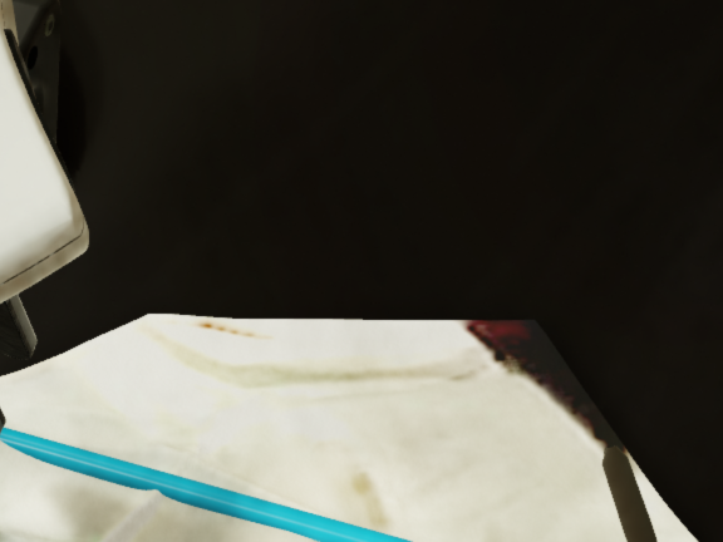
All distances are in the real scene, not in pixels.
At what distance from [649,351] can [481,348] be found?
5.0 cm

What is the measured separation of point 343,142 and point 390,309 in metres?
0.073

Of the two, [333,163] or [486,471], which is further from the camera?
[333,163]

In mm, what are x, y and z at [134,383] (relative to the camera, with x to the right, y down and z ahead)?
(-65, 32, 725)

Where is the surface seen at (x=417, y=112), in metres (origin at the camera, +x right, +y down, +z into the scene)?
(0.018, -0.051, 0.813)

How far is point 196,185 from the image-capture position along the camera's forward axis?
2.584ft

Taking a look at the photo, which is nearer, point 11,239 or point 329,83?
point 11,239

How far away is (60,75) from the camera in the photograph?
0.821 m

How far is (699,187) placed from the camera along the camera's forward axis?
0.792 metres

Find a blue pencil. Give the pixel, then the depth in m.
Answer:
(192, 496), 0.692 m

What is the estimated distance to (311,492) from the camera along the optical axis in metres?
0.699

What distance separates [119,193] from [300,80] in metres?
0.077

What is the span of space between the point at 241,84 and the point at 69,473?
17.3cm

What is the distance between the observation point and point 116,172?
791 millimetres

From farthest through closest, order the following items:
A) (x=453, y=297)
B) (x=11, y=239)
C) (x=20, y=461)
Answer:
1. (x=453, y=297)
2. (x=20, y=461)
3. (x=11, y=239)

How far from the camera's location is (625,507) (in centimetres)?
57.5

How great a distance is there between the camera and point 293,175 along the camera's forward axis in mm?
792

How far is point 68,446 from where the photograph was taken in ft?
2.303
